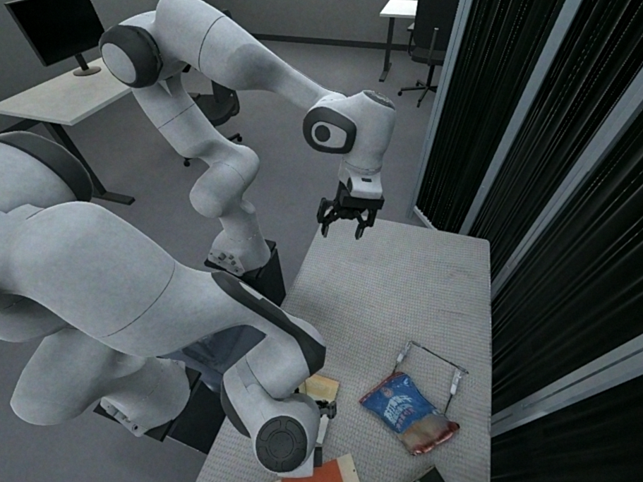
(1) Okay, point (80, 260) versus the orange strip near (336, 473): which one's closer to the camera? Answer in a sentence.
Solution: Of point (80, 260) and the orange strip near (336, 473), the camera is closer to point (80, 260).
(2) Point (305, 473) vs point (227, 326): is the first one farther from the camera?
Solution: Yes.
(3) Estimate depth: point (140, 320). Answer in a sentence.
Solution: The camera is separated from point (140, 320) by 29.7 centimetres.
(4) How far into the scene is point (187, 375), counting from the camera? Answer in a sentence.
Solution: The z-distance from the camera to point (187, 375) is 81.3 centimetres.
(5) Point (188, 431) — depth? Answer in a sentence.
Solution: The depth at point (188, 431) is 81.4 centimetres.
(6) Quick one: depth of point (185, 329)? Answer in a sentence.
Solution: The distance between the lens and point (185, 329) is 33.3 centimetres.
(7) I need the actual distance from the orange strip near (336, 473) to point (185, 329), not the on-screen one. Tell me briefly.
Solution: Straight-line distance, the orange strip near (336, 473) to point (185, 329): 57.7 centimetres.
